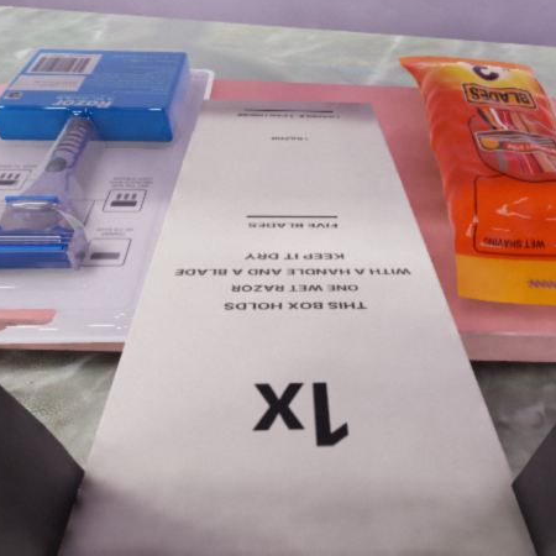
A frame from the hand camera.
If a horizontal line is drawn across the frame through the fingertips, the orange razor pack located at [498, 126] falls above it.
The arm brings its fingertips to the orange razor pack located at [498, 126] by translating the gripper 3.1 inches to the right, 3.5 inches up and 6.0 inches forward.
